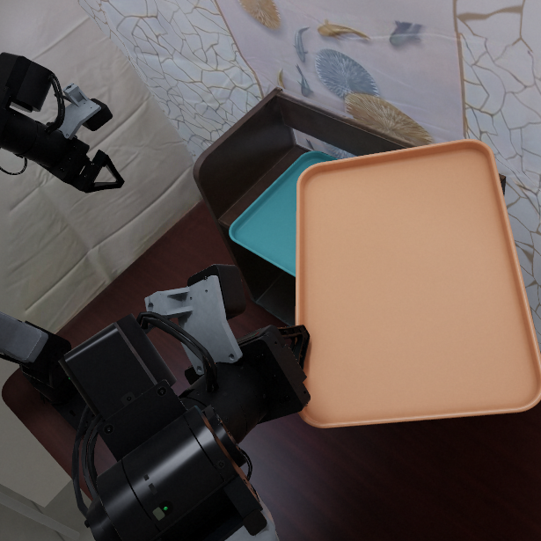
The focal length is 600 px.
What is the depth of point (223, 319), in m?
0.46
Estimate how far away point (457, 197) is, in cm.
62.1
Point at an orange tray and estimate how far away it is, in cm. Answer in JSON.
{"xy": [425, 307], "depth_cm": 56.2}
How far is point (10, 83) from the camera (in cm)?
81.1
